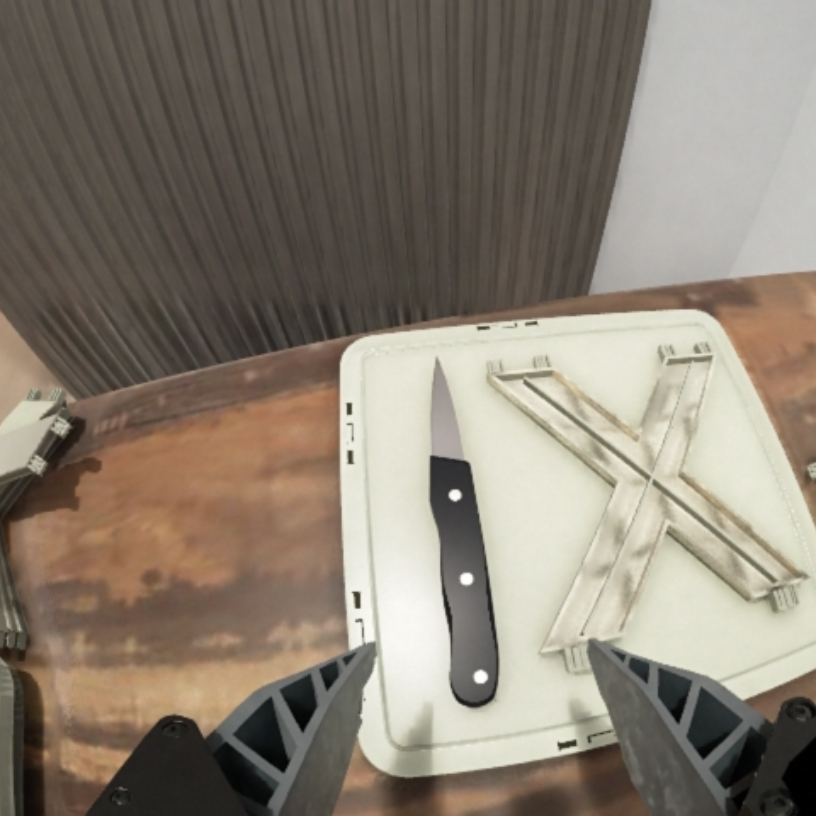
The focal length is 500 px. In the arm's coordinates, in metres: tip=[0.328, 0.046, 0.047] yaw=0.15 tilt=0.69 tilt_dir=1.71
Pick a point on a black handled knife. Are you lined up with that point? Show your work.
Black handled knife: at (478, 663)
Where the gripper would land if it went straight down: (474, 668)
Error right in the picture ≈ 0.002 m
Error up in the picture ≈ 0.003 m
Picture right, in the arm's axes = (cos(yaw), sin(yaw)) = (cos(0.15), sin(0.15)) = (0.989, 0.149)
Picture up, in the arm's axes = (-sin(yaw), cos(yaw)) = (-0.149, 0.989)
Move = error right · picture right + error up · picture up = 0.002 · (0.989, 0.149) + 0.003 · (-0.149, 0.989) = (0.002, 0.003) m
New position = tip + move = (0.328, 0.046) + (0.002, 0.003) = (0.330, 0.049) m
Length of the move = √(0.002² + 0.003²) = 0.004 m
Lined up (within 0.02 m)? 0.004 < 0.02, so yes
